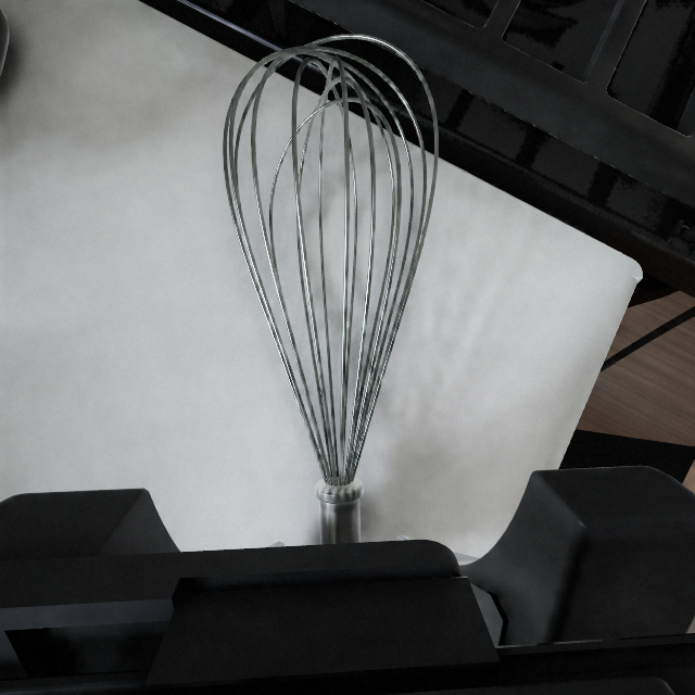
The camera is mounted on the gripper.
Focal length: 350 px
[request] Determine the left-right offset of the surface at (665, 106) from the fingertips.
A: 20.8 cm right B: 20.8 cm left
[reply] A
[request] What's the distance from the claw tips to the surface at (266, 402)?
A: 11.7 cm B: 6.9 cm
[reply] B
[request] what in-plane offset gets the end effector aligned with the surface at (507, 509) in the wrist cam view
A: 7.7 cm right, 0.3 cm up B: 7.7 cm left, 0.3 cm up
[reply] A
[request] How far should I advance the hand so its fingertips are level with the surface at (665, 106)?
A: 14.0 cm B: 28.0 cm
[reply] A
